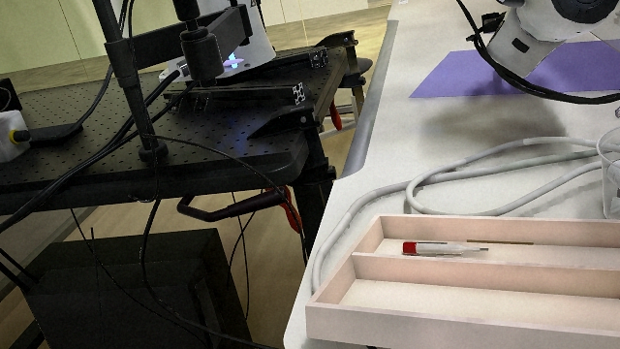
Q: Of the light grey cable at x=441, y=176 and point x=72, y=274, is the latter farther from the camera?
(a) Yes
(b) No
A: a
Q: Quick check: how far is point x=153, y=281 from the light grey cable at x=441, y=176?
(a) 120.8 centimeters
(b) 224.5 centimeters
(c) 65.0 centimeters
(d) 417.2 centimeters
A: c
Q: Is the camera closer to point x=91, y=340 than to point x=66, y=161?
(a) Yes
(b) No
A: b
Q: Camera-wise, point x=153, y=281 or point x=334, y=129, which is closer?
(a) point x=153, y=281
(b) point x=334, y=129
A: a
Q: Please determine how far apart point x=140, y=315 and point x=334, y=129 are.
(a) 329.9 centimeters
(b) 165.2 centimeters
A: b
